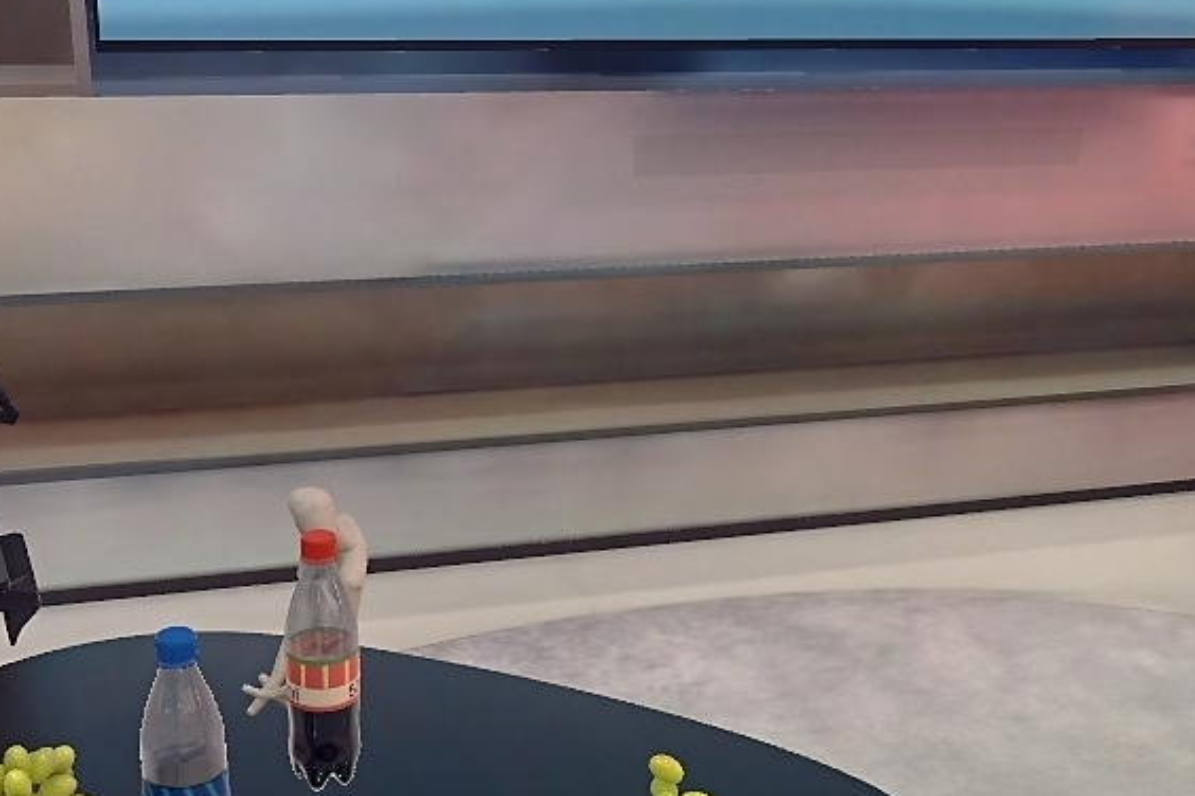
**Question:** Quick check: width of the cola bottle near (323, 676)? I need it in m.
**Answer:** 0.06 m

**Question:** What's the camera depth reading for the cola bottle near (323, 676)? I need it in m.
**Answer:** 1.25 m

